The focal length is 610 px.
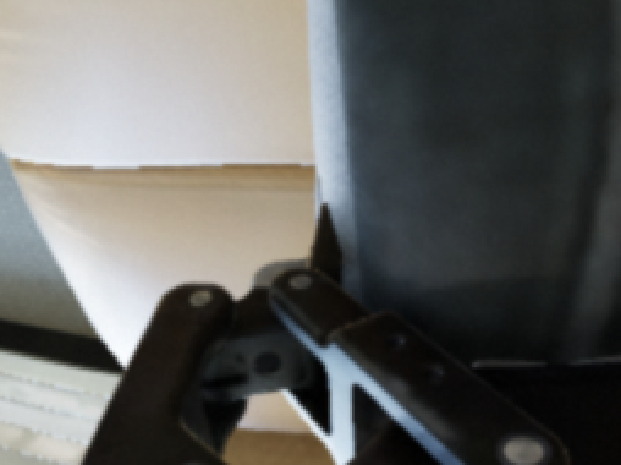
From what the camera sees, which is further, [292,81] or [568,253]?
[292,81]

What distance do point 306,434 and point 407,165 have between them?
934 mm

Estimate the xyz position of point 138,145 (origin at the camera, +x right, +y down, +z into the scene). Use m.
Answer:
(-0.143, -0.071, 0.486)

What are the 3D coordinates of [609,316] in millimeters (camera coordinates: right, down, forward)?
(52, 15, 96)

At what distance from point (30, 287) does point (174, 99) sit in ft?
4.94

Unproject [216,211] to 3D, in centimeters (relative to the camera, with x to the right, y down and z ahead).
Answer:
(-8.5, -1.9, 54.6)

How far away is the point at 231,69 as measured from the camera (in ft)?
1.34

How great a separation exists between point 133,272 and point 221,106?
24.2 cm

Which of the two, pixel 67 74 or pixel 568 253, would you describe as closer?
pixel 568 253

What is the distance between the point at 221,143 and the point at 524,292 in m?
0.41

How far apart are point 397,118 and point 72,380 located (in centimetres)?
178.2

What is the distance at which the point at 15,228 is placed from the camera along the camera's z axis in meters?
1.48

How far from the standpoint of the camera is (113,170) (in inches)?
21.03

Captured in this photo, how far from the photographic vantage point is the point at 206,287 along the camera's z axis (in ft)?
0.38

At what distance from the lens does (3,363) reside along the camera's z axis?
170.3cm

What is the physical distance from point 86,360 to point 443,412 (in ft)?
6.41

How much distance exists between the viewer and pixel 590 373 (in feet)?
0.29

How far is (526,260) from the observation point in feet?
0.30

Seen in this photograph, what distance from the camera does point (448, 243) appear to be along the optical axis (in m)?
0.10

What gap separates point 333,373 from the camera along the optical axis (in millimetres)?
97
